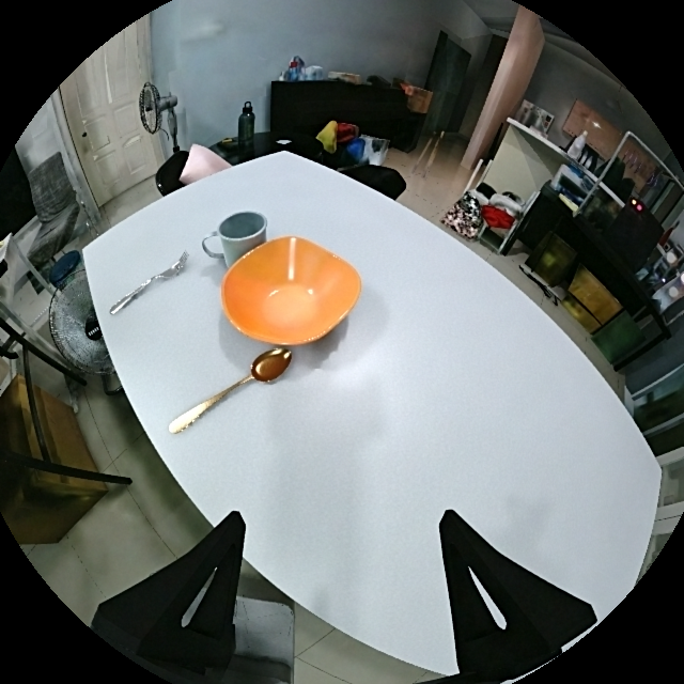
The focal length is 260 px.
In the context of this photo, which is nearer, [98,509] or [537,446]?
[537,446]

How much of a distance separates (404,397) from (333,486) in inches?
6.28

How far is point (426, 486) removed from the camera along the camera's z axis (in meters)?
0.304

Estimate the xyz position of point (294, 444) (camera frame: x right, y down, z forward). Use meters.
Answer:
(-0.060, 0.130, 0.314)

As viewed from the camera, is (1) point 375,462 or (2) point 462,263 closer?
(1) point 375,462

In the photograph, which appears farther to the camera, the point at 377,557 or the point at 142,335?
the point at 142,335

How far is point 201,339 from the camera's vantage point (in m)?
0.367

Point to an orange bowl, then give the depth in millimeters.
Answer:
(292, 311), 408 millimeters

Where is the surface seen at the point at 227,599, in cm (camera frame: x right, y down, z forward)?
(-4.6, 10.4, 6.2)

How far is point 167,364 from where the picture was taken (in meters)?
0.337

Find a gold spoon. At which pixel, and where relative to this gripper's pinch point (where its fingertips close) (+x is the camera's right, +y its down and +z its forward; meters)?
(277, 362), offset (-0.091, -0.049, 0.272)

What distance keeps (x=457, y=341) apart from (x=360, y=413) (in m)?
0.218

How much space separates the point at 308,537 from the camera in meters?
0.256

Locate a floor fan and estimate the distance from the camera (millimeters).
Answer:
(75, 299), 657 millimeters

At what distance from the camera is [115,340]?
0.339 meters

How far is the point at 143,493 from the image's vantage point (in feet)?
2.525

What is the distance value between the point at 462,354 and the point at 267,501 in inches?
14.67

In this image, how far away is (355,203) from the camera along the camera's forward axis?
60.4 centimetres

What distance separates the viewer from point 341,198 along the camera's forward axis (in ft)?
2.002

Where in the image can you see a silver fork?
(175, 270)

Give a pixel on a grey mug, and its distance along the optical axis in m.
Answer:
[241, 239], 0.368 m

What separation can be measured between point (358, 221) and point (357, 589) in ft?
2.216
